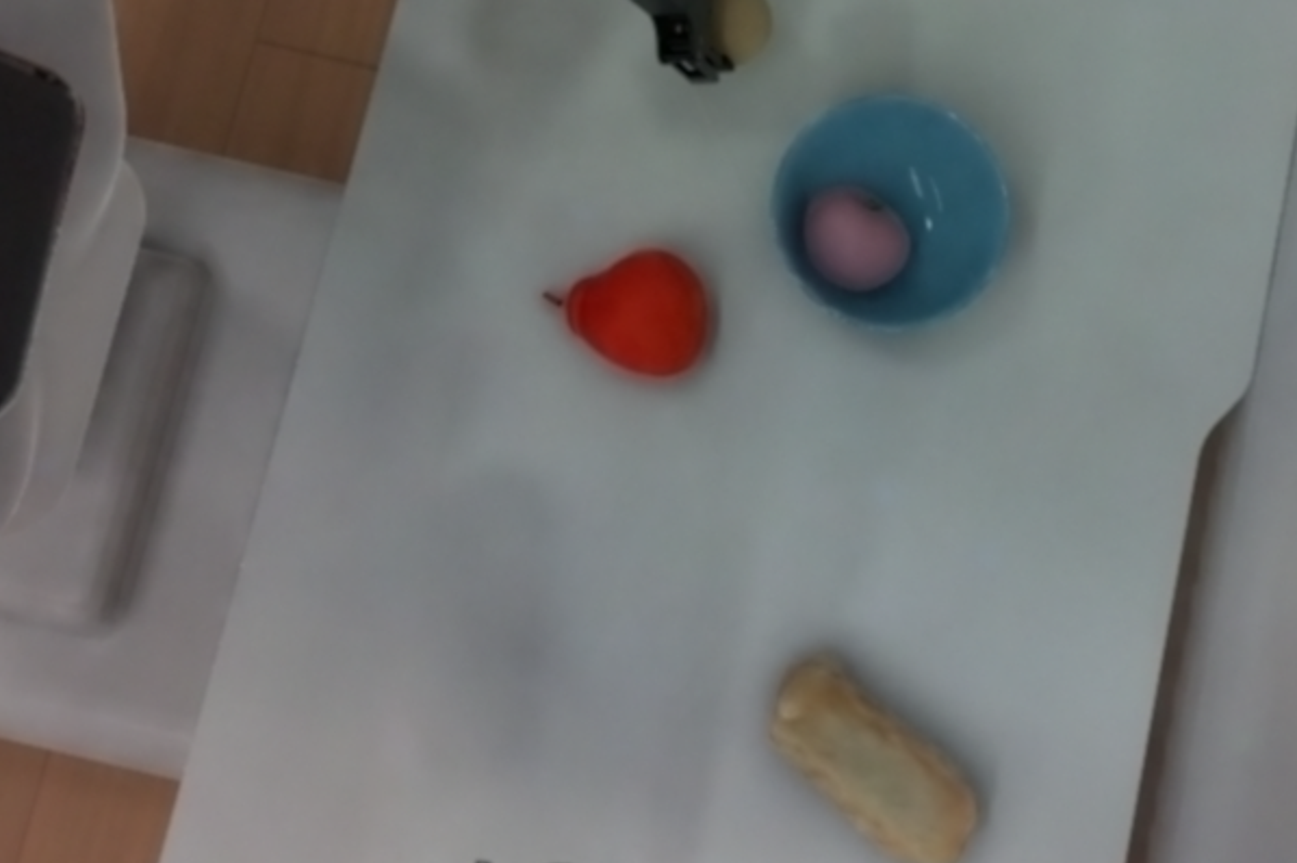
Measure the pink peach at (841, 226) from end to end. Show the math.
Physical size ≈ 7.1 cm
Endpoints: (813, 198), (892, 277)
Size in pixels = √((892 - 813)² + (277 - 198)²) = 112 px
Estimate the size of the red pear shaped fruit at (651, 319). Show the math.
Physical size ≈ 8.3 cm
Endpoints: (603, 271), (696, 364)
Size in pixels = √((696 - 603)² + (364 - 271)²) = 132 px
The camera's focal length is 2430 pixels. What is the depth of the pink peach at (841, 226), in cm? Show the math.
Depth = focal length · physical size / size in pixels = 2430 · 7.1 / 112 = 154.0 cm
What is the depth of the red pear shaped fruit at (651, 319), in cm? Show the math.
Depth = focal length · physical size / size in pixels = 2430 · 8.3 / 132 = 152.8 cm
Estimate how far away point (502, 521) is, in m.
1.534
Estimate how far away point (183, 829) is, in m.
1.485
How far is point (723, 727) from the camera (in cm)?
150.6
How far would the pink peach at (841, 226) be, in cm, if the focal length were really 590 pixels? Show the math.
Depth = focal length · physical size / size in pixels = 590 · 7.1 / 112 = 37.4 cm
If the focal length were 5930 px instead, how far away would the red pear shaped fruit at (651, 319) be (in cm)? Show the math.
Depth = focal length · physical size / size in pixels = 5930 · 8.3 / 132 = 372.9 cm
